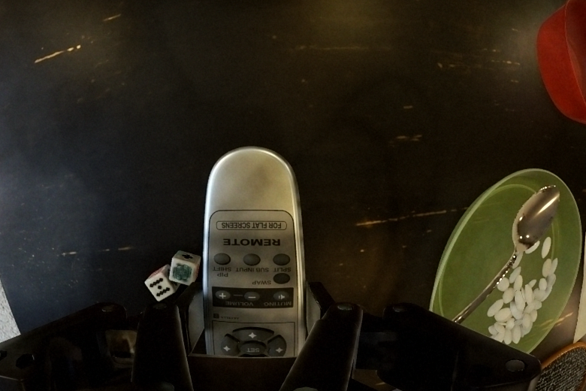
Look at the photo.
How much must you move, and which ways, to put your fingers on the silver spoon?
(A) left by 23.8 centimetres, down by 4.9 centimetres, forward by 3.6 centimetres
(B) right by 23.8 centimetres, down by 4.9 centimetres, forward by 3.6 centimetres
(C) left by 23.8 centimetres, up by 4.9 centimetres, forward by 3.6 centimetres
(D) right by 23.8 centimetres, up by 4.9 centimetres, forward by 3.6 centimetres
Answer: (D)
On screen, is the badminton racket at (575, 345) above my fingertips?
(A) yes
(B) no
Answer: (B)
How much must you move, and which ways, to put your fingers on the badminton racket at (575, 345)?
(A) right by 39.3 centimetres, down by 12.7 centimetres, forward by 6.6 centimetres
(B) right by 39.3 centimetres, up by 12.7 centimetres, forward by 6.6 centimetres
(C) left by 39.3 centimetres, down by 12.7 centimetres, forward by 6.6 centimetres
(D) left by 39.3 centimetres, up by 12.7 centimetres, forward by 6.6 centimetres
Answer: (A)
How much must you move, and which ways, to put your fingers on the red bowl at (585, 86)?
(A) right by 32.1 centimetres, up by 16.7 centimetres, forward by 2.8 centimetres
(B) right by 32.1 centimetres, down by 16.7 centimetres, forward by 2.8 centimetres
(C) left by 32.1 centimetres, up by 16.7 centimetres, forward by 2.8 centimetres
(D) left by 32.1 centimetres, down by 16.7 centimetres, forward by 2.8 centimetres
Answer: (A)
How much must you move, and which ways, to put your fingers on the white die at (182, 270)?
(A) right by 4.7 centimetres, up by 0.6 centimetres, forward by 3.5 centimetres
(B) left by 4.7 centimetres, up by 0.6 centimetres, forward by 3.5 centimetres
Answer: (B)
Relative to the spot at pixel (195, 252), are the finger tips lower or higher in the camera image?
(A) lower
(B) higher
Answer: (A)
